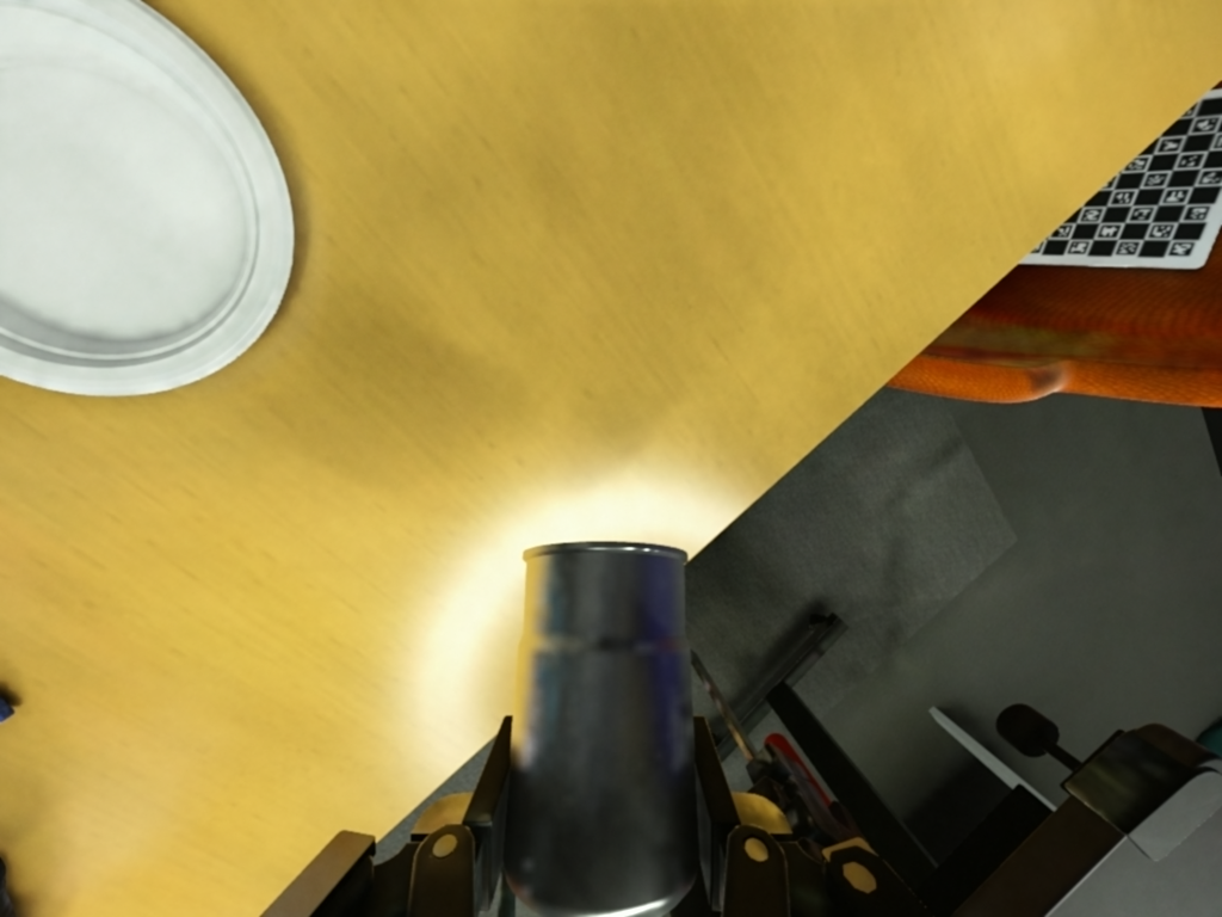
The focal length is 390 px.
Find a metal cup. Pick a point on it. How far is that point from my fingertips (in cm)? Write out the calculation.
Where the fingertips would meet: pixel (603, 737), depth: about 13.0 cm
Metal cup: pixel (621, 779), depth: about 9.1 cm
Forward = object depth - fingertip depth = 9.1 - 13.0 = -3.9 cm
Right of the fingertips: about 0.5 cm
Down from the fingertips: about -1.9 cm
Distance = sqrt(forward^2 + right^2 + down^2) = sqrt((-3.9)^2 + 0.5^2 + (-1.9)^2) = 4.4 cm
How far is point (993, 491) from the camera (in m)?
1.30
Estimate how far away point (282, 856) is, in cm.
26.7
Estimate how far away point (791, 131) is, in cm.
23.4
